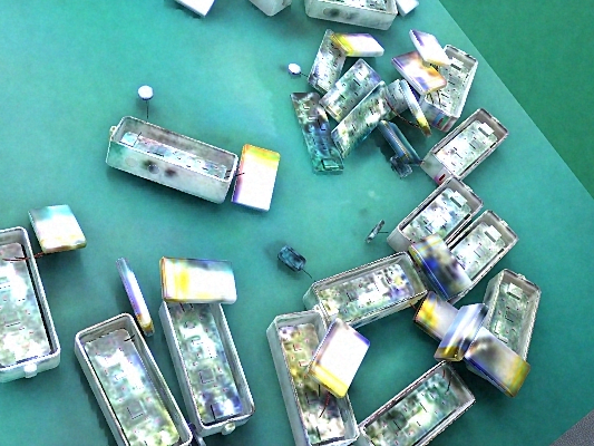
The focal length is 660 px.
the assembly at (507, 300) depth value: 34 cm
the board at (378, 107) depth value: 37 cm
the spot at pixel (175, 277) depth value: 27 cm
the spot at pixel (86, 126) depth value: 32 cm
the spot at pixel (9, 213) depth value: 29 cm
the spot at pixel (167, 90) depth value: 35 cm
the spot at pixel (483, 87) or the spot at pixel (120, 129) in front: the spot at pixel (120, 129)
